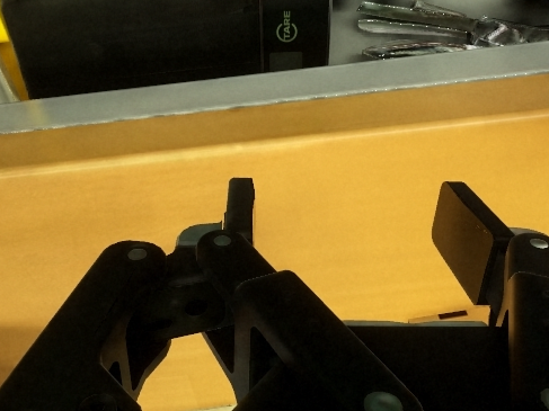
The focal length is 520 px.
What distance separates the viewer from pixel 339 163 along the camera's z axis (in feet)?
0.769

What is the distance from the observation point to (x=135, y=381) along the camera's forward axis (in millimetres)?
109

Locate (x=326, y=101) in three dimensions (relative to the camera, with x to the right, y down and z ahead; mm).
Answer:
(25, -50, 250)

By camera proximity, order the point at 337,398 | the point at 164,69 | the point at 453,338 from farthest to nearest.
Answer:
the point at 164,69 > the point at 453,338 > the point at 337,398

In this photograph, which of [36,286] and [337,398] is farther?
[36,286]

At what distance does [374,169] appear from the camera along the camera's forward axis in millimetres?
238

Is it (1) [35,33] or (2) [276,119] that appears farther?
(1) [35,33]

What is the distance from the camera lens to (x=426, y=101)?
0.791 ft

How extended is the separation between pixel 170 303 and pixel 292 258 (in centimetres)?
16.0

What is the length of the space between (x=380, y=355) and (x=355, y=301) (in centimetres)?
20.8

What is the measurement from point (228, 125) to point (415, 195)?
0.095 m

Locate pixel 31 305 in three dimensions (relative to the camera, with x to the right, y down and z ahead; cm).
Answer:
(-13.4, 5.5, 28.2)

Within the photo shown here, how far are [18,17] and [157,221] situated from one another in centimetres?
16.6

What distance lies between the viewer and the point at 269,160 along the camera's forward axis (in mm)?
231

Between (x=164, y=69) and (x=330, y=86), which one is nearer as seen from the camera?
(x=330, y=86)

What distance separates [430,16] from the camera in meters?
0.333

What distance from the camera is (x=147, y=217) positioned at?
0.813 feet

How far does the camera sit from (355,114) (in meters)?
0.238

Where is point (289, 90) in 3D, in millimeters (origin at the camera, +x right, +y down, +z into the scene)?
(7, -58, 263)

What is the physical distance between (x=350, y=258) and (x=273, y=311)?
18.8cm

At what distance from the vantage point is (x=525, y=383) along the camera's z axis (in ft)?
0.251

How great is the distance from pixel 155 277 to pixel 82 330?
0.070ft

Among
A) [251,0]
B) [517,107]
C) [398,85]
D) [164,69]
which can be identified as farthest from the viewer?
[164,69]
